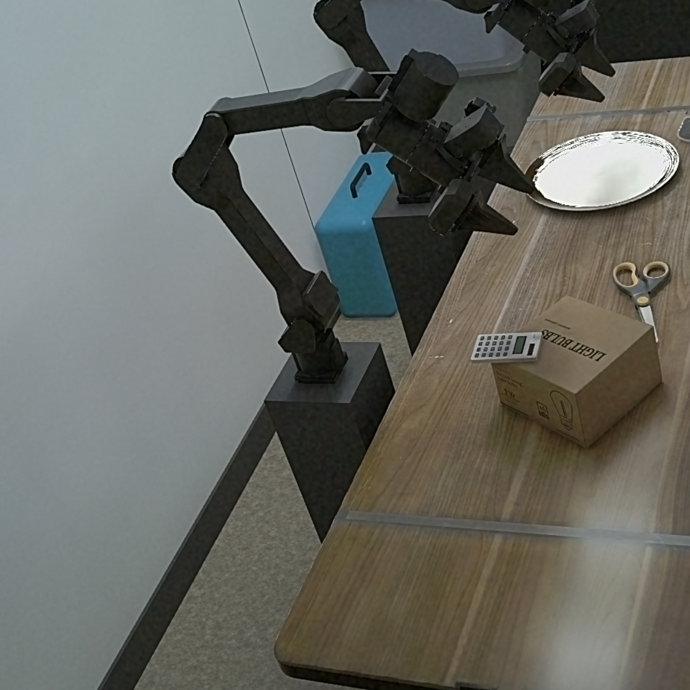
Operator: Check if the white plate located at (580, 173) is closer to camera than the cardboard packing box located at (580, 405). (yes/no)
Robot: no
Operator: Estimate depth: point (187, 604). Answer in m.
Robot: Maybe 2.56 m.
Operator: how far apart the cardboard packing box located at (580, 405) and point (343, 256)
Answer in m.
Robot: Approximately 1.88 m.
Operator: Estimate the camera's range to the white calculator located at (524, 346). Answer in m.
Robot: Around 1.42 m.
Operator: farther from camera: point (343, 615) or point (343, 256)?
Robot: Point (343, 256) is deeper.
